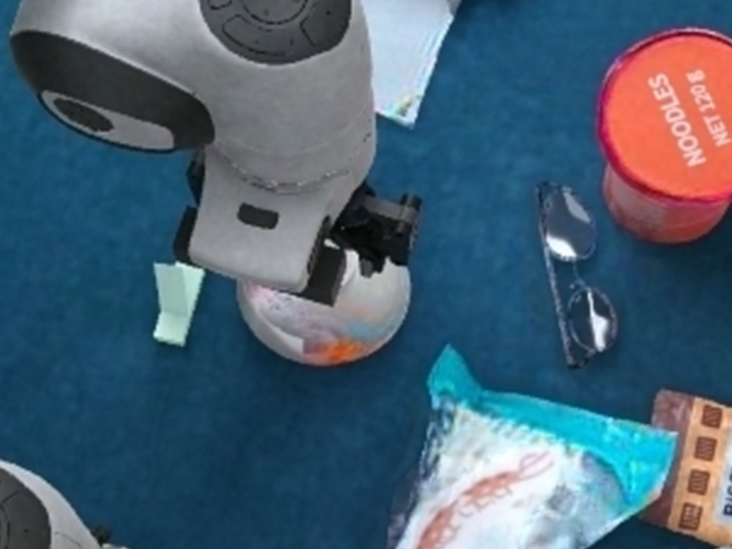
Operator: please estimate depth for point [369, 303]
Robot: 1.25m
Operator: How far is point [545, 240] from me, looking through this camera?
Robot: 1.30m
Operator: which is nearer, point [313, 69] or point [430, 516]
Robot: point [313, 69]
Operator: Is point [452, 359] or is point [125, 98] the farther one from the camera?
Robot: point [452, 359]
